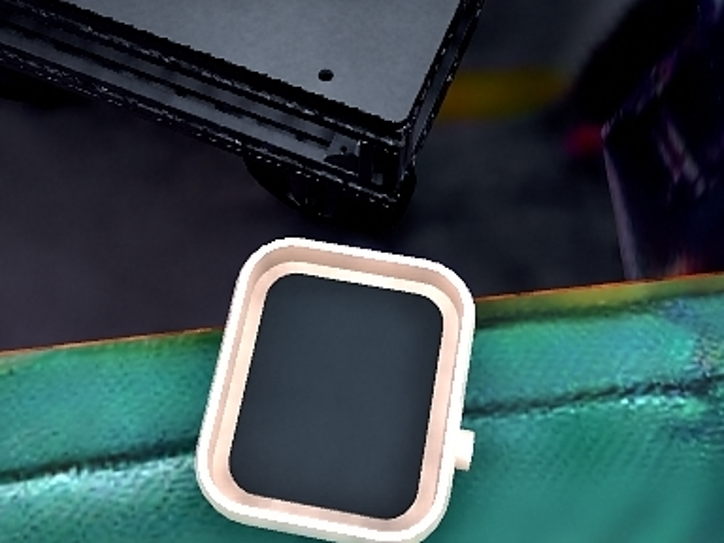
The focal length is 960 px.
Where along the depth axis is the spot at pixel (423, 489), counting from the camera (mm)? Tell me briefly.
145 mm or so.
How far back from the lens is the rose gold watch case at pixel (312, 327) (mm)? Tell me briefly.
About 153 mm from the camera.
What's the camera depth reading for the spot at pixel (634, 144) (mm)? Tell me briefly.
Around 963 mm.
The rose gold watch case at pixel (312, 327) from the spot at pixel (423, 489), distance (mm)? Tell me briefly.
My estimate is 30 mm.
